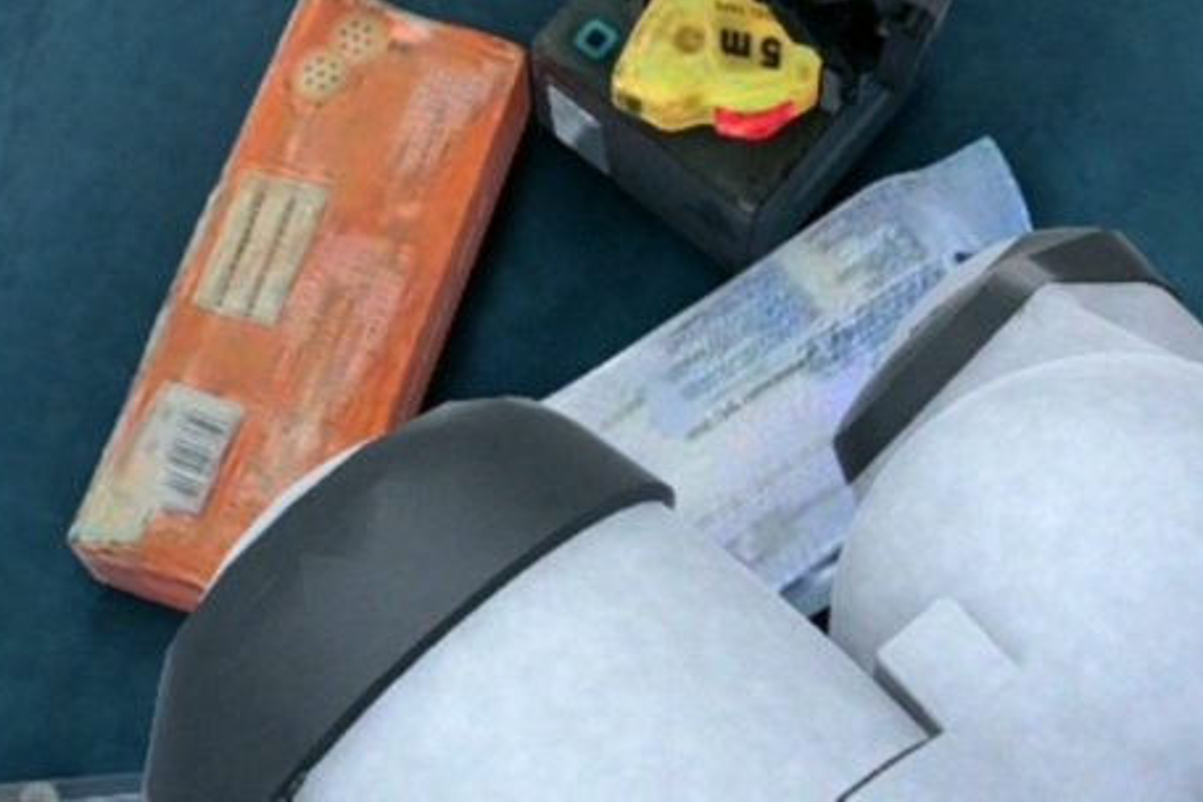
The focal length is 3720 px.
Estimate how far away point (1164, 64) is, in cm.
138.8
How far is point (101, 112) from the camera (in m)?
1.37
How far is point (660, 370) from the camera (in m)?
1.26
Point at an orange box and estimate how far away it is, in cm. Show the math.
Position in the image: (309, 315)
Edges: (182, 609), (434, 21)
Size in the image = √((434 - 182)² + (609 - 21)²) = 640 px
Physical size ≈ 22.6 cm
Distance = focal length × physical size / size in the image = 3720 × 22.6 / 640 = 131.4 cm
